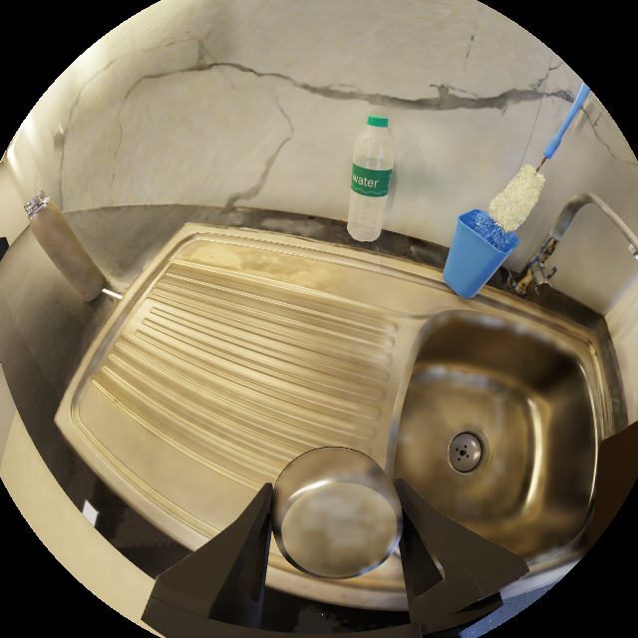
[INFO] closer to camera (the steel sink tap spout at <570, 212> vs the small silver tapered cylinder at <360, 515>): the small silver tapered cylinder
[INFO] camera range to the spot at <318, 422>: 9.7 in
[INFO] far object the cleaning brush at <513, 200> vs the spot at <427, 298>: the spot at <427, 298>
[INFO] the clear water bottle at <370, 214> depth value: 13.5 in
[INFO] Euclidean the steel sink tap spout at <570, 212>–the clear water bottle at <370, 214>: 12.8 in
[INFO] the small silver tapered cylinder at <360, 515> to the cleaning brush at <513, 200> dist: 12.3 in
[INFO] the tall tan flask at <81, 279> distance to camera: 11.5 in
